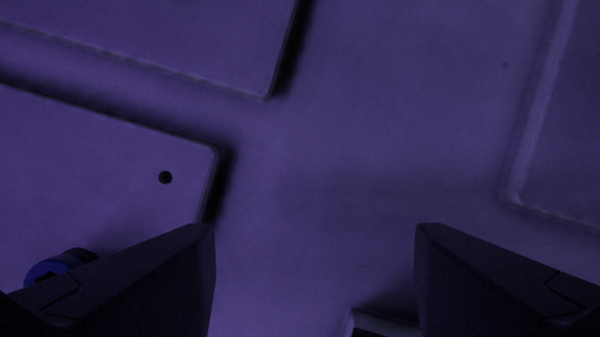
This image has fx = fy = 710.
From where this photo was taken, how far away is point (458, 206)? 18.1 cm
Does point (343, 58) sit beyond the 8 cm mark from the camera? Yes
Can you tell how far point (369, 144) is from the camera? 18.2 cm
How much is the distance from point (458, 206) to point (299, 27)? 6.2 cm
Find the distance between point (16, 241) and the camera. 17.6 cm
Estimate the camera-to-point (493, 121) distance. 18.0 cm
